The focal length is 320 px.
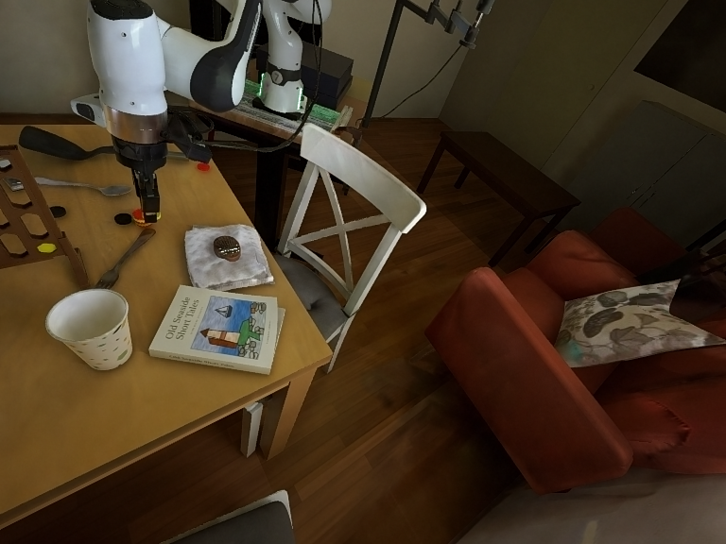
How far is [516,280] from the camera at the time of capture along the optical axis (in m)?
1.479

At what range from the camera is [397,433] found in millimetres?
1318

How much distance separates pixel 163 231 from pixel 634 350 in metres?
1.351

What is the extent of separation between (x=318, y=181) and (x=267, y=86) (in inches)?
47.95

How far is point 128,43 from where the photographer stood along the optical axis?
42.4 cm

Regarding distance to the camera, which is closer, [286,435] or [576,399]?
[576,399]

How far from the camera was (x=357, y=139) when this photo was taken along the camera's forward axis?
4.015 feet

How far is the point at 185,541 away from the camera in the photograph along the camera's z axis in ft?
1.942

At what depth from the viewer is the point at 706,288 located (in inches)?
49.65

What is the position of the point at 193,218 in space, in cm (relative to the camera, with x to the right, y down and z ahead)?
(-40.5, -12.7, 76.9)

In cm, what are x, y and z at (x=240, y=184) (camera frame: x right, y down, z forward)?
(-79.4, -56.7, 208.8)

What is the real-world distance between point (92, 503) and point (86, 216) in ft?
2.789

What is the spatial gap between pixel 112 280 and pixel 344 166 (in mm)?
607

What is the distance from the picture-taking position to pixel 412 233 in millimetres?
2273

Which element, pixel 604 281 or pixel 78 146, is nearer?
pixel 78 146

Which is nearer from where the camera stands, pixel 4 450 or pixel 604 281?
pixel 4 450

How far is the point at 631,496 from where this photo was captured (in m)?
0.821

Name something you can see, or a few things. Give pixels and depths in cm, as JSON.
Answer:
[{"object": "black spatula", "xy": [55, 148], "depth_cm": 75.6}, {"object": "white cloth", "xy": [257, 267], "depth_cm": 68.8}, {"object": "paperback book", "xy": [231, 342], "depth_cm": 56.3}, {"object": "brown game rack", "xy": [49, 222], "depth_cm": 51.2}, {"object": "white chair", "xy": [319, 153], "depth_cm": 92.2}, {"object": "paper cup", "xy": [99, 314], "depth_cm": 50.0}]
